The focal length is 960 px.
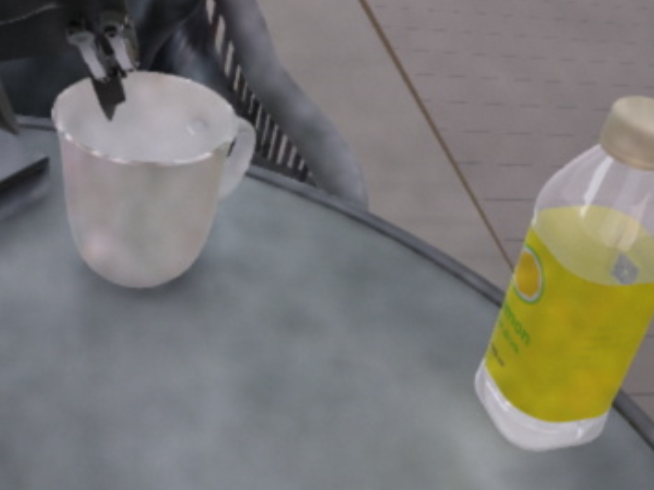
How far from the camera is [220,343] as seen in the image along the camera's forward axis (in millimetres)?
511

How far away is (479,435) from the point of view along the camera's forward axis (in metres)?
0.488

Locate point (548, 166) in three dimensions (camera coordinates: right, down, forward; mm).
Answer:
(520, -184, 2279)

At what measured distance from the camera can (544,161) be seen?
229.8 cm

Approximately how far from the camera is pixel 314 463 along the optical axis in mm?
455

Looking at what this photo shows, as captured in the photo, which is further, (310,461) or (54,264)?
(54,264)

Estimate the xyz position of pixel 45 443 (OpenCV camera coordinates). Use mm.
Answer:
(-130, 91, 439)

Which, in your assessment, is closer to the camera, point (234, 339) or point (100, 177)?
point (100, 177)

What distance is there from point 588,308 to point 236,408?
17.6 cm

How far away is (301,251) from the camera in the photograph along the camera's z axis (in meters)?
0.589

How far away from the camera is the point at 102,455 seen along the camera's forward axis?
0.438 meters

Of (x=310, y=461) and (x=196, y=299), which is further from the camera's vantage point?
(x=196, y=299)

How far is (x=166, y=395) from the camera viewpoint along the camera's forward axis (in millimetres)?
475

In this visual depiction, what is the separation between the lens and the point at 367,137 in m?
2.247

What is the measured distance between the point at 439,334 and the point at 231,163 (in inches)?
6.25

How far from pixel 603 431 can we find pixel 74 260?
1.001 ft

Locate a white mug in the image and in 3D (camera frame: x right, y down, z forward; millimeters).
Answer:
(148, 221), at (-91, -12, 488)

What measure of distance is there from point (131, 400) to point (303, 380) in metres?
0.089

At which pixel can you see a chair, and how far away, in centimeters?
[277, 98], 77.0 centimeters
